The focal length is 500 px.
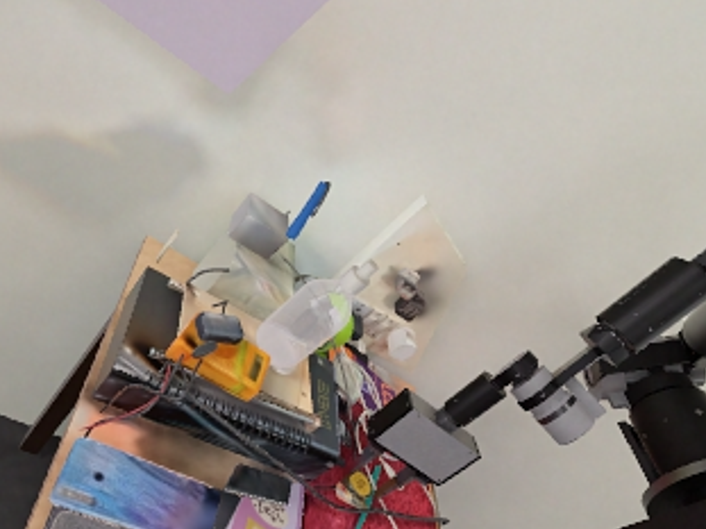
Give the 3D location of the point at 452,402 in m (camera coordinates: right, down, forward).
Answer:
(0.128, 0.200, 0.709)

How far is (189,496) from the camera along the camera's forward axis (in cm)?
54.7

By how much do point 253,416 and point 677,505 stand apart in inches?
25.64

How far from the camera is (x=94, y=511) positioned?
46.0 centimetres

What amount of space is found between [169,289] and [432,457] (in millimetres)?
449

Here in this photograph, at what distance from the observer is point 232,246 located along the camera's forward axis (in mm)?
734

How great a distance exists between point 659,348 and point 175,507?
0.827 metres

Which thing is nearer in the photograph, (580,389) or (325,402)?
(580,389)

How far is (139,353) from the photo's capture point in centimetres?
57.3

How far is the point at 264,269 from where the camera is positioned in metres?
0.737

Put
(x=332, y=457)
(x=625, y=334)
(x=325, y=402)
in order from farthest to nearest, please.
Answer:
(x=325, y=402) → (x=332, y=457) → (x=625, y=334)

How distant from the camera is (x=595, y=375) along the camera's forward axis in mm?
953

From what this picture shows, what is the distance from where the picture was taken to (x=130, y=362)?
21.85 inches

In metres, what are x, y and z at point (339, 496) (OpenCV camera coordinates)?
(-0.030, 0.360, 0.740)

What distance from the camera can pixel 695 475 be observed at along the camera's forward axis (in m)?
0.741

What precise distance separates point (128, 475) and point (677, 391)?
2.752 ft

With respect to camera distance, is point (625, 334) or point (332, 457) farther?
point (332, 457)
